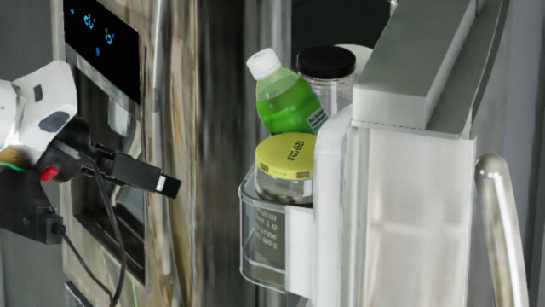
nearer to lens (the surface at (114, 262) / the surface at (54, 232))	the surface at (54, 232)
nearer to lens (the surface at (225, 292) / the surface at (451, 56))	the surface at (451, 56)
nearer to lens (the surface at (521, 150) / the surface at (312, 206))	the surface at (312, 206)
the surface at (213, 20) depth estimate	2.70 metres
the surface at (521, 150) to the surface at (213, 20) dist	0.48 metres
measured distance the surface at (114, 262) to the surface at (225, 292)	0.25 metres
